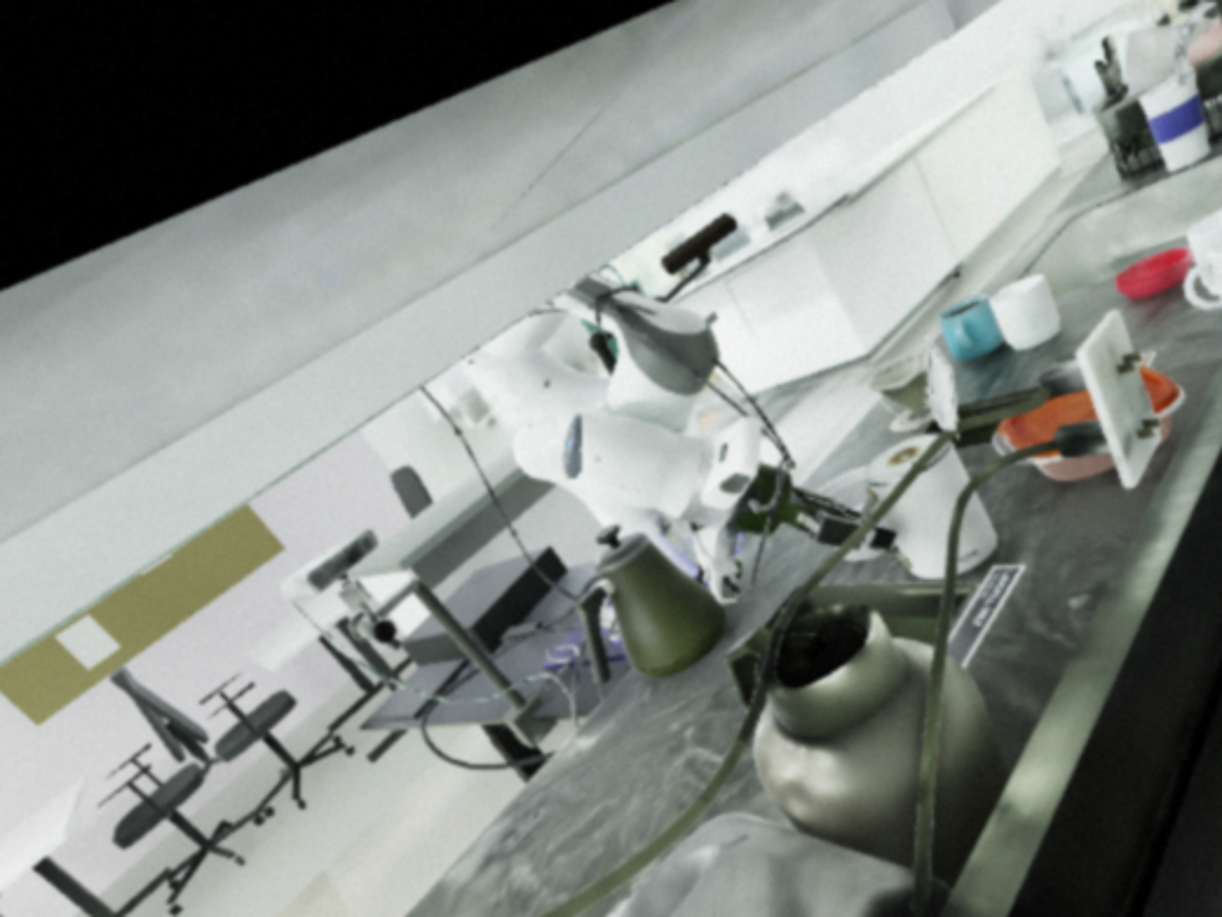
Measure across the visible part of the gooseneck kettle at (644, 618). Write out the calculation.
True size ≈ 15.2 cm
Edge pixels: (616, 570), (676, 672)
Size in the image = sqrt((676 - 616)^2 + (672 - 570)^2) = 118 px
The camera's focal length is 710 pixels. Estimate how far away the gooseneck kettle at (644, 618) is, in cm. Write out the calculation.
Distance = focal length * true size / size in the image = 710 * 15.2 / 118 = 91.5 cm
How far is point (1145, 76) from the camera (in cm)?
153.7
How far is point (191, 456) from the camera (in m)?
0.423
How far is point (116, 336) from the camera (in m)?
0.205
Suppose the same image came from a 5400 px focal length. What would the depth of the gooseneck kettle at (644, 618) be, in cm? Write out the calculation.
Distance = focal length * true size / size in the image = 5400 * 15.2 / 118 = 695.6 cm
